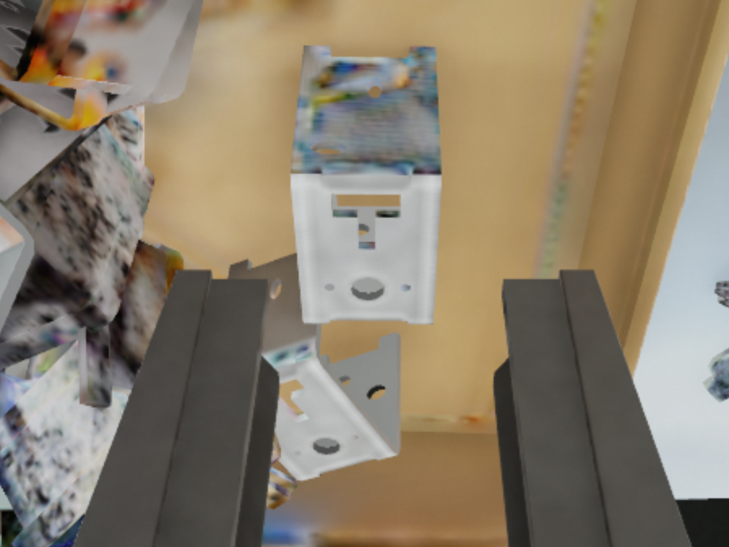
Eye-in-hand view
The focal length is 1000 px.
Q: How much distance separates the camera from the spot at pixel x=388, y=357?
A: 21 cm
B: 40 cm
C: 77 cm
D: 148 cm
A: A
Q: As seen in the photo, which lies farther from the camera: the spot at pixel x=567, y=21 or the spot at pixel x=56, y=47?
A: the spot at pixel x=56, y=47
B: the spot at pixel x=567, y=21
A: B
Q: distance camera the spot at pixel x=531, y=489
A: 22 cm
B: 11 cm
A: B
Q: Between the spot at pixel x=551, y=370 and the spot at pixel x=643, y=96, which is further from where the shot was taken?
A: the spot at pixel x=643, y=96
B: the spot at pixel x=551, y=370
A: A
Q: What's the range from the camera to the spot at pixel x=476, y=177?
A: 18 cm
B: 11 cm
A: A
